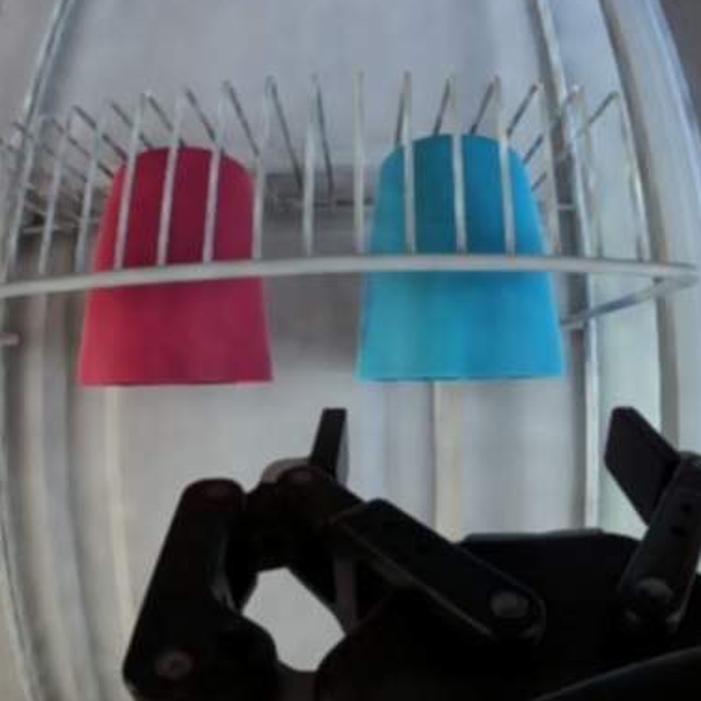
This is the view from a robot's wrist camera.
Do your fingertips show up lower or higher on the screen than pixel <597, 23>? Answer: lower
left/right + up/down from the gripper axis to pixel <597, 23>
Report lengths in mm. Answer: 108 mm right; 194 mm up
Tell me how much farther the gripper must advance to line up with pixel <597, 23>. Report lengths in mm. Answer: ~173 mm
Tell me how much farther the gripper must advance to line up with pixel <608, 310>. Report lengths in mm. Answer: ~34 mm
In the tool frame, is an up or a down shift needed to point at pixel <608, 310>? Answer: up
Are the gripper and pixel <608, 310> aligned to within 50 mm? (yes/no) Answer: no
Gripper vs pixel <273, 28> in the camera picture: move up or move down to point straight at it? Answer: up
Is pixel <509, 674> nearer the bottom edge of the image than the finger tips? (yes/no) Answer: yes
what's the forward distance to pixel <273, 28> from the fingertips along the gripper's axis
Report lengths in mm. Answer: ~157 mm
